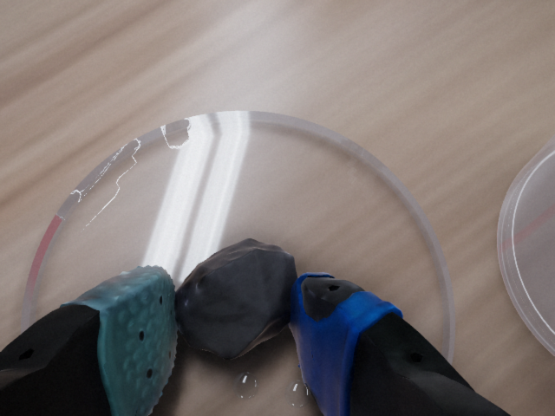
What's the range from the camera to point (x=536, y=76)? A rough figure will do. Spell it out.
fourteen centimetres

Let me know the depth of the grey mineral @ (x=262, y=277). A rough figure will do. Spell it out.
eleven centimetres

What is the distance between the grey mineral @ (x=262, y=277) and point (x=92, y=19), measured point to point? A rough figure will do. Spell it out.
nine centimetres

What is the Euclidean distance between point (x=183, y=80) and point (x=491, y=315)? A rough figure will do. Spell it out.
nine centimetres

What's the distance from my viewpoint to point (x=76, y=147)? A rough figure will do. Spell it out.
fourteen centimetres

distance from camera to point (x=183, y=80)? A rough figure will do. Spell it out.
fourteen centimetres

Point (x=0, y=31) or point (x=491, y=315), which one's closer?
point (x=491, y=315)

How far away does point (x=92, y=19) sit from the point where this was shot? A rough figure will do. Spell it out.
fifteen centimetres

